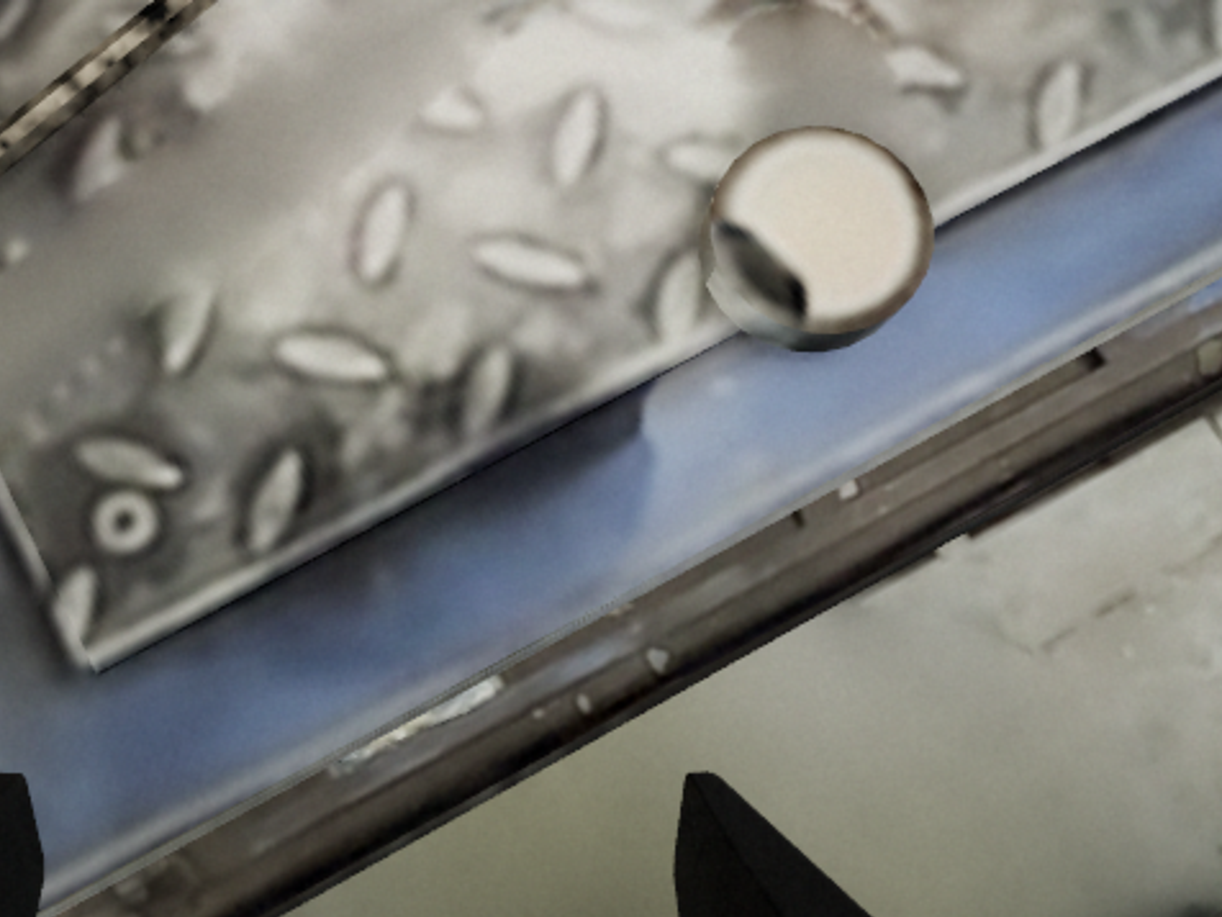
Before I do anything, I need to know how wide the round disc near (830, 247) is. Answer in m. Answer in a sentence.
The width of the round disc near (830, 247) is 0.045 m.
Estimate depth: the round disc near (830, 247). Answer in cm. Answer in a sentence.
Measured from the camera, the round disc near (830, 247) is 23.2 cm away.
